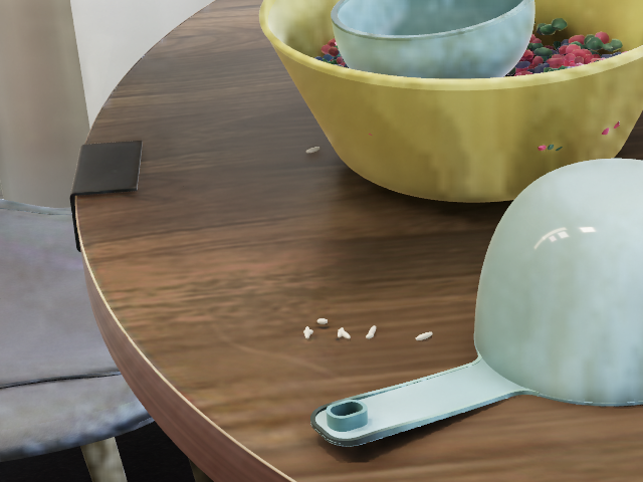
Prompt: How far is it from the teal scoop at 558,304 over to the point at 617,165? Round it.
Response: roughly 6 centimeters

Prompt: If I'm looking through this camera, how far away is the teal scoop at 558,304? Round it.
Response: roughly 52 centimeters

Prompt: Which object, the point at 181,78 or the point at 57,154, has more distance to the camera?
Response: the point at 57,154

